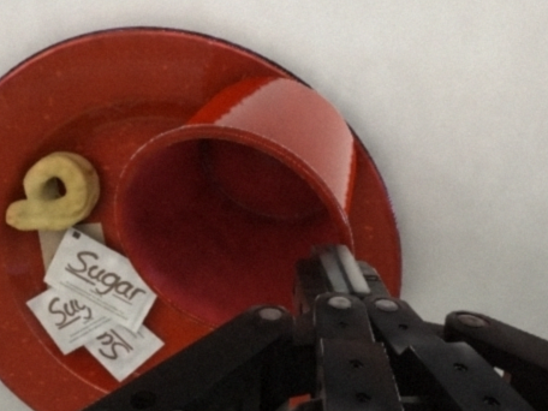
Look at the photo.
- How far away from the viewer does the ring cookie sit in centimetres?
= 27.3
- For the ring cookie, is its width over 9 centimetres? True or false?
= False
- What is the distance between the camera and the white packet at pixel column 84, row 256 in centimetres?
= 28.1
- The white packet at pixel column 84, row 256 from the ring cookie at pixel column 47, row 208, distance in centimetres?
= 3.4
